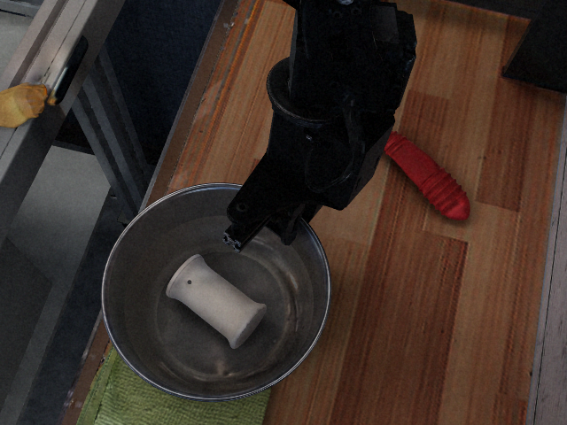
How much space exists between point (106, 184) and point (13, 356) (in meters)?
0.242

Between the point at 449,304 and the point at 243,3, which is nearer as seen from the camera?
the point at 449,304

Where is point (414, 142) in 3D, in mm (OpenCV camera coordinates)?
(91, -48, 453)

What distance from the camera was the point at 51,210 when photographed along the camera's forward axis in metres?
0.830

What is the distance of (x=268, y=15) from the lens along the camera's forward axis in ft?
1.628

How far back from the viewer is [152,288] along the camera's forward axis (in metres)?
0.387

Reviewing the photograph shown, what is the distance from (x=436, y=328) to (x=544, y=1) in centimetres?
21.4

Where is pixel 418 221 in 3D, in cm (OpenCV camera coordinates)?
(8.9, 0.6, 42.9)

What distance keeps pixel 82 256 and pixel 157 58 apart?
0.262 meters

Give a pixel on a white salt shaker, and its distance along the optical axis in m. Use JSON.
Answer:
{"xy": [221, 310], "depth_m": 0.357}

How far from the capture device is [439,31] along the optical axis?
0.494m

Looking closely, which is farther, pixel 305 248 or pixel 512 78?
pixel 512 78

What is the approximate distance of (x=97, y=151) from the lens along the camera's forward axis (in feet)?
2.480

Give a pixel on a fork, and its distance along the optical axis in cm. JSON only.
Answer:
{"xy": [409, 156], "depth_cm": 43.3}

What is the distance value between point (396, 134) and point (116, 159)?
0.419 m

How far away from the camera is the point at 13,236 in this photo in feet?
2.671

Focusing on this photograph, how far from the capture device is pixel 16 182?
1.507ft

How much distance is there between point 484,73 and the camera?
47.9 centimetres
